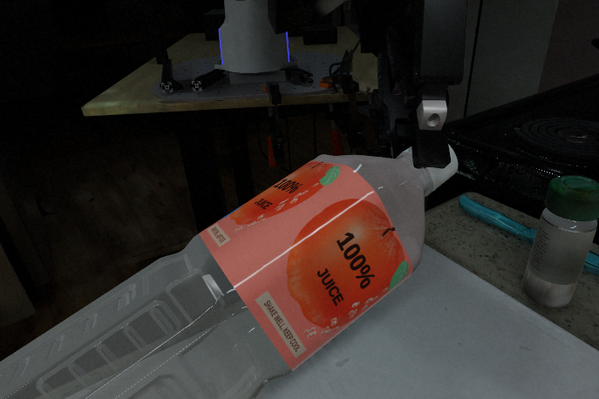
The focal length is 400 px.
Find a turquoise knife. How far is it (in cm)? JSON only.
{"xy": [488, 214], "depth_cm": 47.6}
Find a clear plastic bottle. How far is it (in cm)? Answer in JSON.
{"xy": [159, 330], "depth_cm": 17.5}
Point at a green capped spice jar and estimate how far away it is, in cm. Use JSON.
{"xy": [557, 250], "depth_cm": 33.0}
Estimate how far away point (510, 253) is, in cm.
43.1
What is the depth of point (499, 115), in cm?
65.3
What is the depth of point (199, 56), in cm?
125.6
